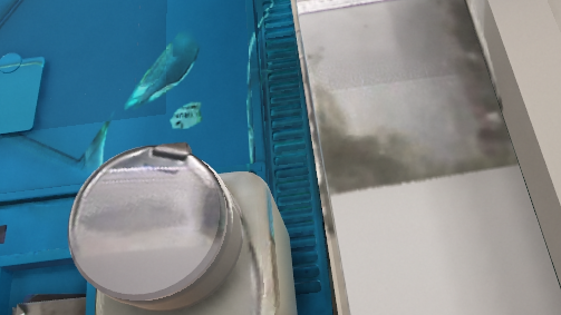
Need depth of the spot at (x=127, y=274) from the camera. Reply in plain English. The z-distance from the camera to the spot at (x=127, y=274) is 4.6 inches.
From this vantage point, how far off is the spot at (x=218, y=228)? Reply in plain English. The range from the camera to the spot at (x=218, y=228) is 4.7 inches.
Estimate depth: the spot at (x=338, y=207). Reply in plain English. From the viewpoint of this photo, the spot at (x=338, y=207) is 4.5 inches away.
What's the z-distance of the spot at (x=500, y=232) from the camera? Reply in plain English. The spot at (x=500, y=232) lies at roughly 4.2 inches from the camera.
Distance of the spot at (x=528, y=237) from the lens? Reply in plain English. The range from the camera to the spot at (x=528, y=237) is 4.1 inches.
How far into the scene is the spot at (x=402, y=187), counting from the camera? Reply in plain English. In camera coordinates, the spot at (x=402, y=187) has a depth of 4.5 inches.
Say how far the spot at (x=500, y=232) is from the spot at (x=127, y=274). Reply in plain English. As the crow flies, the spot at (x=500, y=232) to the spot at (x=127, y=274) is 3.4 inches.
